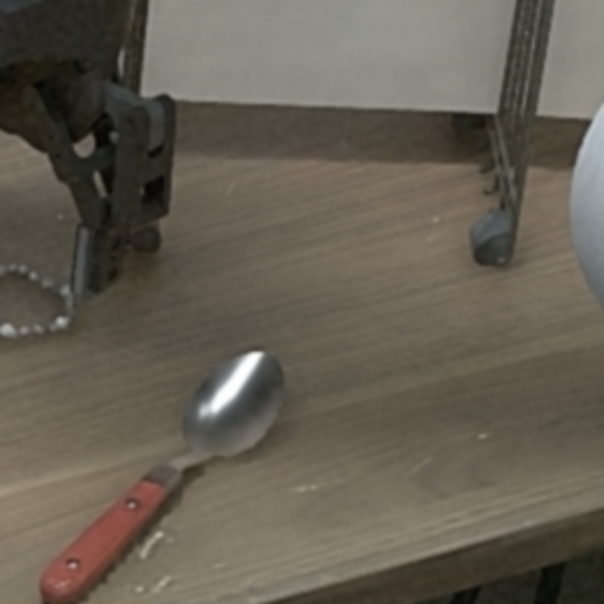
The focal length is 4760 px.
(1) Estimate the distance from the camera to the red handled utensil at [241, 424].
[a] 6.8 feet
[b] 11.0 feet
[c] 4.1 feet
Solution: a
(2) Distance, the red handled utensil at [241, 424] to the point at [463, 549]?
[a] 0.6 feet
[b] 0.3 feet
[c] 0.4 feet
Solution: c
(3) Find the real distance, not the image one, between the point at [151, 336] and the point at [214, 195].
[a] 0.4 feet
[b] 0.8 feet
[c] 0.2 feet
[d] 1.5 feet
Solution: a
